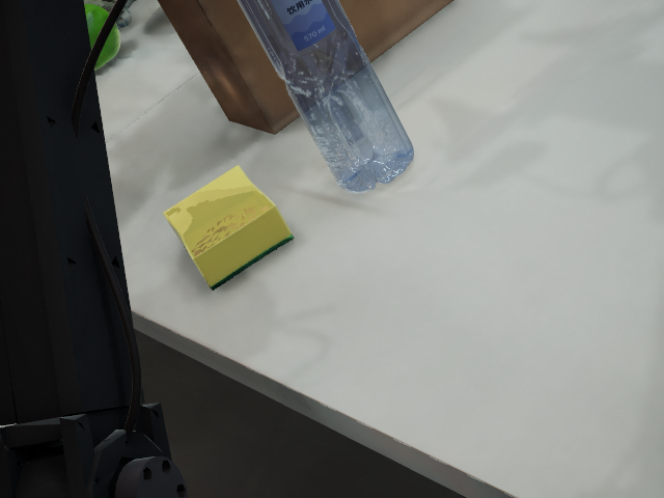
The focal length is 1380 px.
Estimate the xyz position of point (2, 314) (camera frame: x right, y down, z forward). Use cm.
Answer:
(-13.8, 2.8, 57.8)

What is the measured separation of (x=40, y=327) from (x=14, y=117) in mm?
88

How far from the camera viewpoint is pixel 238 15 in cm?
110.6

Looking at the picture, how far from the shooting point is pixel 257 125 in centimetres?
116.1

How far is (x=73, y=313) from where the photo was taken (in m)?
0.566

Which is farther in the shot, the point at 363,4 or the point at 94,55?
the point at 363,4

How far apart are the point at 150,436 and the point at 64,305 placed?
0.236 ft

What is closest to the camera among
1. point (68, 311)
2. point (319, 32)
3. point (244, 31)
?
point (68, 311)

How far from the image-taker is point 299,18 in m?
0.908

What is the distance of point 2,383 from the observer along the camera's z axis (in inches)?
22.75

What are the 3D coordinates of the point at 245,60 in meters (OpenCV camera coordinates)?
(-0.070, -0.152, 1.116)

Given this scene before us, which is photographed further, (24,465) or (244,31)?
(244,31)

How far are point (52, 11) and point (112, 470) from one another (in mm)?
197

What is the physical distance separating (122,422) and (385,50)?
25.80 inches

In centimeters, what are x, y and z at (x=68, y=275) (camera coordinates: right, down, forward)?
(-10.8, 1.1, 56.8)

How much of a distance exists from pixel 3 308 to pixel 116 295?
0.158ft

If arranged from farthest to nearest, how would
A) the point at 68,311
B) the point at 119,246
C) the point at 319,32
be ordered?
the point at 319,32, the point at 119,246, the point at 68,311

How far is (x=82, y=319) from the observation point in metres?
0.571

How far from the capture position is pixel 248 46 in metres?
1.115

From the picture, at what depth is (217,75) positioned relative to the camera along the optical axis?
1.164m

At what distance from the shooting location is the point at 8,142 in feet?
1.895

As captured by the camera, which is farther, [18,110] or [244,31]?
[244,31]

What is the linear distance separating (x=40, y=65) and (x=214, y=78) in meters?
0.601
